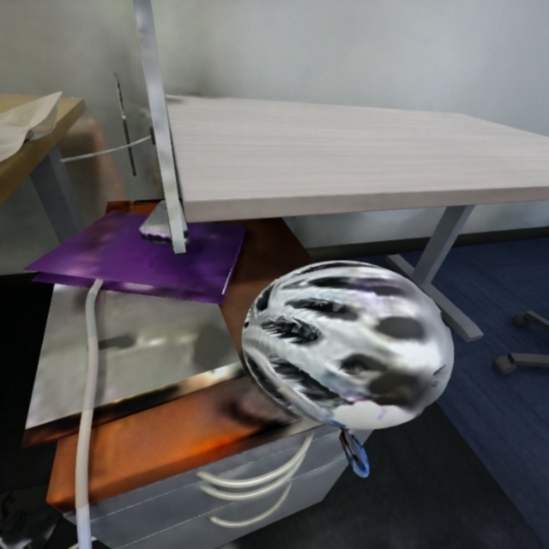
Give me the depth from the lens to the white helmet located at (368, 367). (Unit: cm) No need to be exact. 27 cm
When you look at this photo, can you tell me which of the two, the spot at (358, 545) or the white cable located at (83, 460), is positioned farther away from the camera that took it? The spot at (358, 545)
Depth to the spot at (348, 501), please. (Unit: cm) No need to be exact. 71 cm
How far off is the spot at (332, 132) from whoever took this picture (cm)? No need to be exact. 65 cm
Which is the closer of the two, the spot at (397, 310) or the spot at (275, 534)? The spot at (397, 310)
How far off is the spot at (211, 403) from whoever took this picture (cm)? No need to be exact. 31 cm
